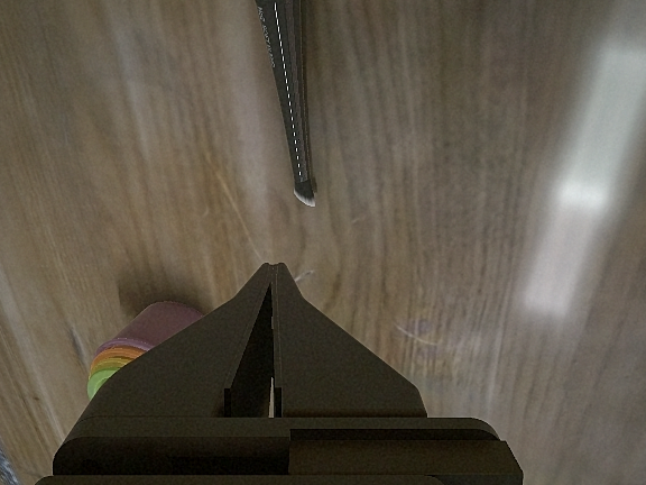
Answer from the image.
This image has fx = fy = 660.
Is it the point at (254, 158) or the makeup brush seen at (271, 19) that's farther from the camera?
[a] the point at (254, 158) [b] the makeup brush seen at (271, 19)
[a] the point at (254, 158)
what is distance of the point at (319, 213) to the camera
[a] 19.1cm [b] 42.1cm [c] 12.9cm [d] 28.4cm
[d] 28.4cm
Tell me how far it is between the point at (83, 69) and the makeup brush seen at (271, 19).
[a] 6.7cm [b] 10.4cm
[b] 10.4cm
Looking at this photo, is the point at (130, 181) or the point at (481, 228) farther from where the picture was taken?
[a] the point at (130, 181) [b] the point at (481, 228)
[a] the point at (130, 181)
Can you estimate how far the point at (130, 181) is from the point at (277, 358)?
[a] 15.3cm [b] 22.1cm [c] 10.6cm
[b] 22.1cm
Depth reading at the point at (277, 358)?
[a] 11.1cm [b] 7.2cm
[a] 11.1cm
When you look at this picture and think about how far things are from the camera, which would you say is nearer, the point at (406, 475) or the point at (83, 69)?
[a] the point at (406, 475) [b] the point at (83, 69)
[a] the point at (406, 475)
